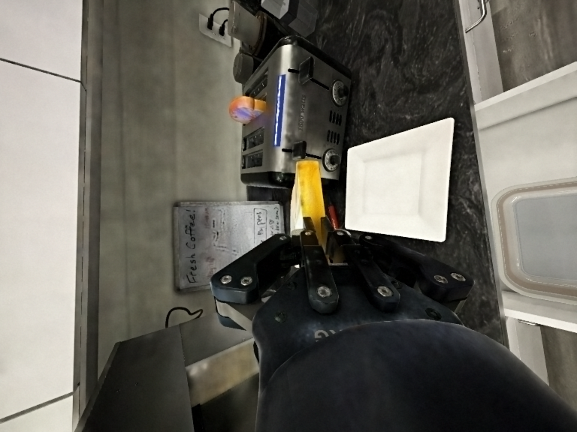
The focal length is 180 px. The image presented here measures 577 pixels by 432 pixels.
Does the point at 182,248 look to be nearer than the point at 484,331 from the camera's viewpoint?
No

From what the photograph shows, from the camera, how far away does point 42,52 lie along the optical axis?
0.223 meters

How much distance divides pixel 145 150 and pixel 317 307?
68.1 centimetres

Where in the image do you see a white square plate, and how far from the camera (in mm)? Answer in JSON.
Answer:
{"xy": [383, 172], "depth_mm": 343}

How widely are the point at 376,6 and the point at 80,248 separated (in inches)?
26.38

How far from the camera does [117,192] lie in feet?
1.599

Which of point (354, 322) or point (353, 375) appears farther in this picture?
point (354, 322)

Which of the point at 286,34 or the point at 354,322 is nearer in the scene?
the point at 354,322

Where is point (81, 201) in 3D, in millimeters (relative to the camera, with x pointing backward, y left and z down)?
(-237, 278, -20)

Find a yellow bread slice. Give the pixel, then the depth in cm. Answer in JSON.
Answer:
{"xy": [306, 190], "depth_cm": 16.7}

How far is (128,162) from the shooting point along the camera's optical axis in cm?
50.7

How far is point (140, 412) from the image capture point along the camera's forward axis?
0.702ft

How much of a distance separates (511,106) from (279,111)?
388 millimetres

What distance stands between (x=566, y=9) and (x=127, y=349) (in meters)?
1.701

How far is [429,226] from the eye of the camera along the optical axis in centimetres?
27.8

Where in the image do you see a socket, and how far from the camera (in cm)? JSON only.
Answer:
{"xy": [215, 34], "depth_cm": 68.1}

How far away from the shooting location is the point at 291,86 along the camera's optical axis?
32.4 cm

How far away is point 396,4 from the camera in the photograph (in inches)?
12.98

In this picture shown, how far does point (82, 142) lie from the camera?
241mm

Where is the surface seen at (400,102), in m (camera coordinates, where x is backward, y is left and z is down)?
(-0.325, -0.207, -0.210)
